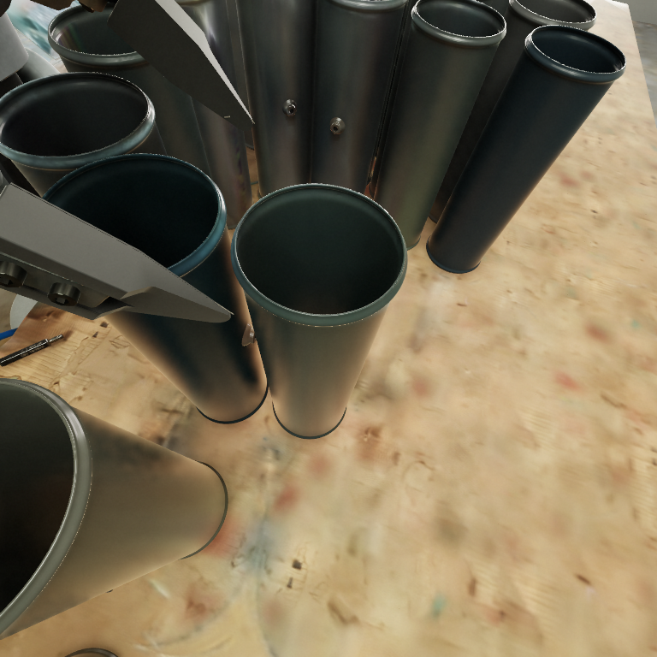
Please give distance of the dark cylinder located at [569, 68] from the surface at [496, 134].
approx. 77mm
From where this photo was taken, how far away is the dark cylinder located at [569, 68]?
approx. 278mm
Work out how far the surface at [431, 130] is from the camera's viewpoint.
approx. 358mm
